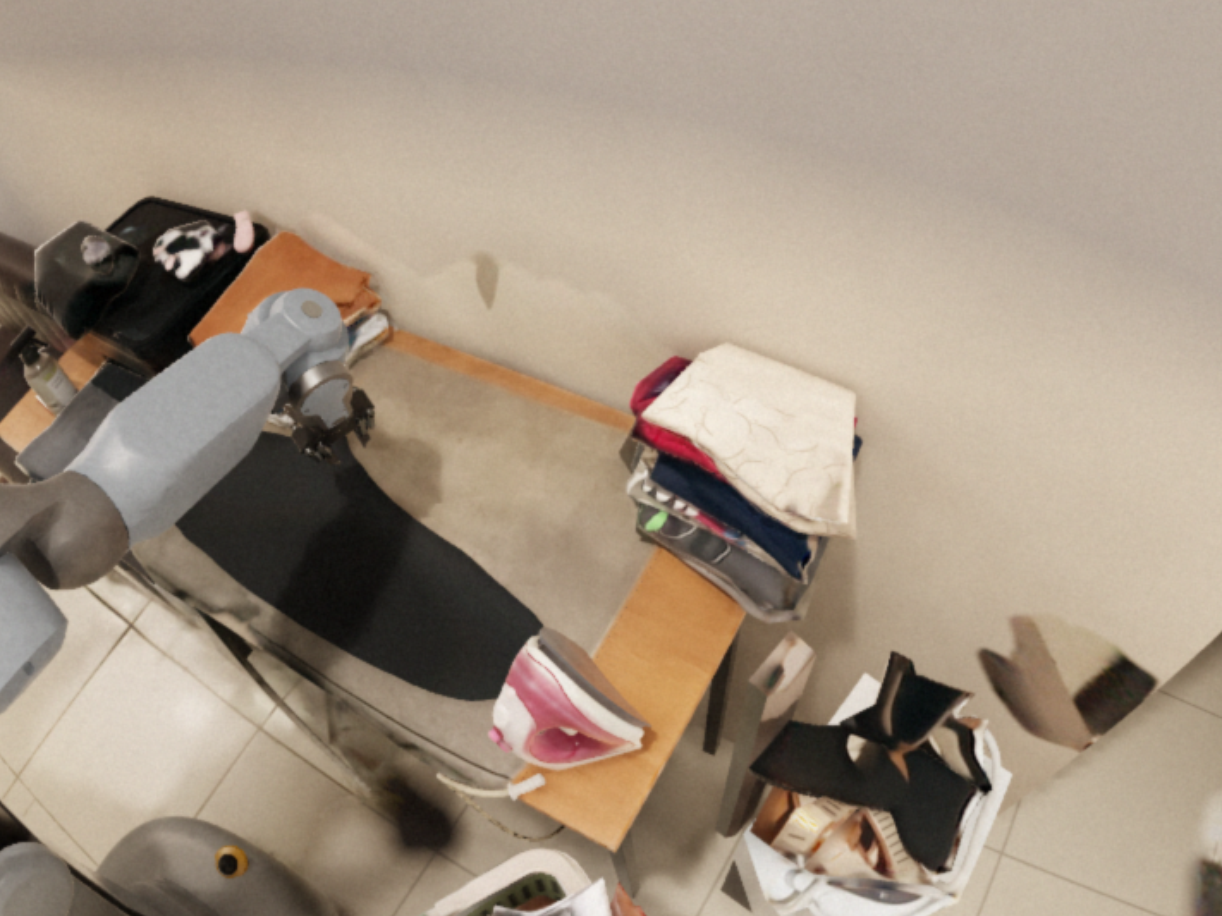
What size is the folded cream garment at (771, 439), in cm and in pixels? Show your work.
True size: about 19.8 cm
Edge pixels: (658, 395), (853, 472)
Apparent size = sqrt((853 - 658)^2 + (472 - 395)^2) = 210 px
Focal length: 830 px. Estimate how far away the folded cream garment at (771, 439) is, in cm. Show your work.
Distance = focal length * true size / apparent size = 830 * 19.8 / 210 = 78.3 cm
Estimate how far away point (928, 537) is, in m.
0.880
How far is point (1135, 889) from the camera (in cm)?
138.0
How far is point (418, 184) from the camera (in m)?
0.877
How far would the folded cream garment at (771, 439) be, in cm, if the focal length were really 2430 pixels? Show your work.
Distance = focal length * true size / apparent size = 2430 * 19.8 / 210 = 229.1 cm
